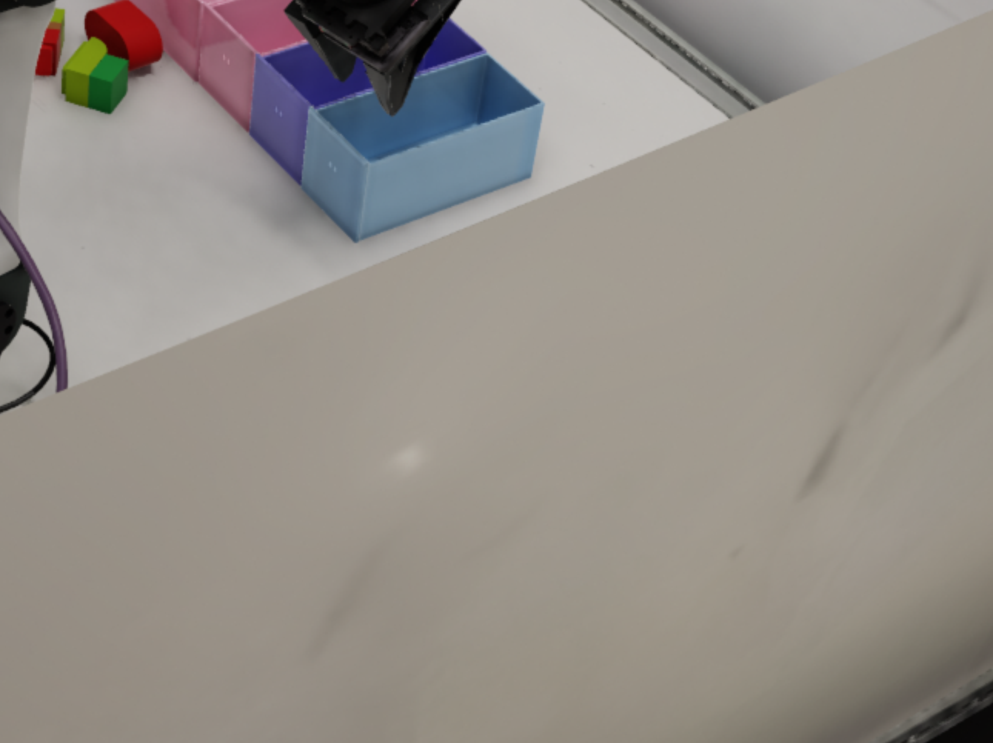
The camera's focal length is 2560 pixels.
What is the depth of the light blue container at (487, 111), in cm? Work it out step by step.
Actual span ~ 19.1 cm
Edges: (301, 184), (543, 110)
Span in the image = sqrt((543 - 301)**2 + (184 - 110)**2) = 253 px
Depth = focal length * actual span / span in the image = 2560 * 19.1 / 253 = 193.3 cm
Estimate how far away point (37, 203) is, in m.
1.890
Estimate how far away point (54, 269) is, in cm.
183.5
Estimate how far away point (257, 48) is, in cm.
204.4
